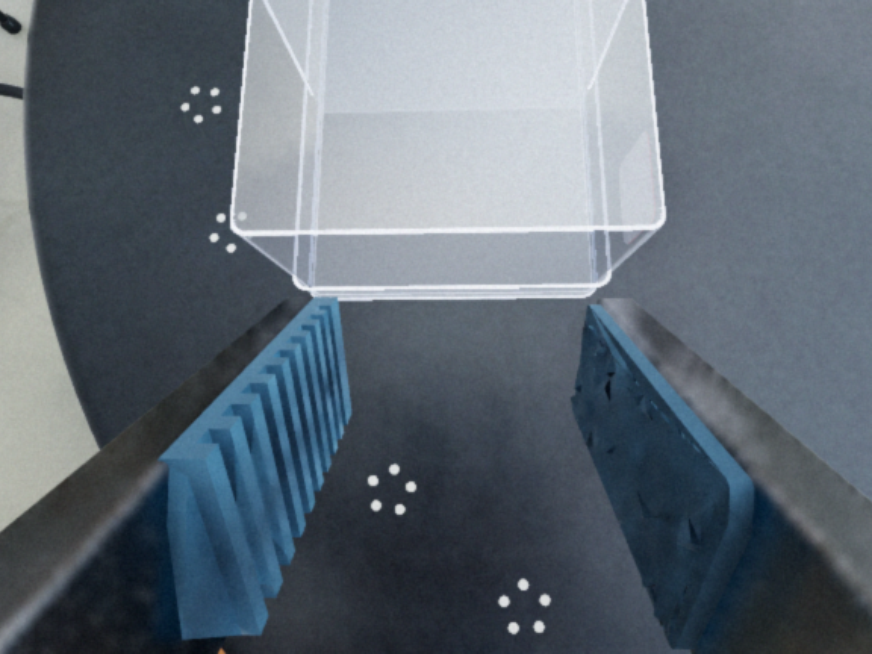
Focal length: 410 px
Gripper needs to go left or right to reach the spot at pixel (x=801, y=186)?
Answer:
Right, judging by the image.
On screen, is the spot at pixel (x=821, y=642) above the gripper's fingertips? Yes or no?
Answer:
No.
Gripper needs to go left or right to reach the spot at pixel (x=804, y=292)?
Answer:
Right, judging by the image.
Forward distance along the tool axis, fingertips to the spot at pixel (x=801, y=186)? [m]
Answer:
Looks like 0.090 meters.
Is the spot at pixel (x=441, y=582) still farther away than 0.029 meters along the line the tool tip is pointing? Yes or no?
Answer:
no
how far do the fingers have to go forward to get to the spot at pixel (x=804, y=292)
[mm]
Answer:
Approximately 69 millimeters.
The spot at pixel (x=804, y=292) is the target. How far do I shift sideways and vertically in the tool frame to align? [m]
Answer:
Move 0.117 meters right and 0.010 meters down.
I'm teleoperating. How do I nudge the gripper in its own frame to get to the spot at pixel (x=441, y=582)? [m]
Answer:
Go 0.005 meters left, 0.088 meters down and 0.018 meters forward.
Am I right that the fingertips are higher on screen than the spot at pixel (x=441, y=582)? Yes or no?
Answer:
Yes.
